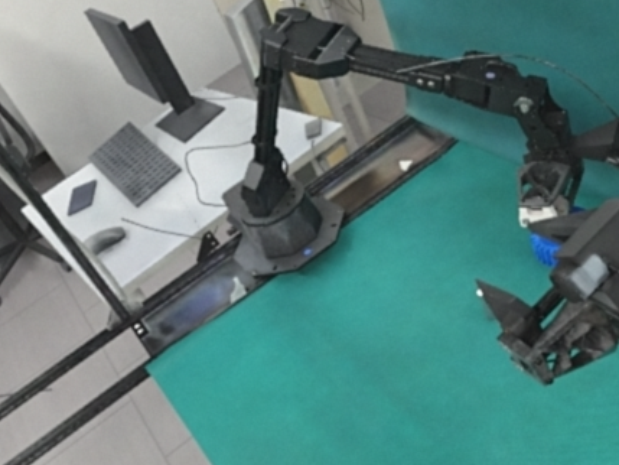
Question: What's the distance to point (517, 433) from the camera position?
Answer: 2.8 feet.

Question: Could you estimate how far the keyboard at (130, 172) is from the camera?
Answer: 6.3 feet.

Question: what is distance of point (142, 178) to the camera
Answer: 6.1 feet.

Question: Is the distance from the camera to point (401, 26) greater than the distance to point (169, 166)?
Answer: No.

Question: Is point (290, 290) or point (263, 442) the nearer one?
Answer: Point (263, 442).

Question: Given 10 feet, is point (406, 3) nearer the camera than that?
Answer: Yes.

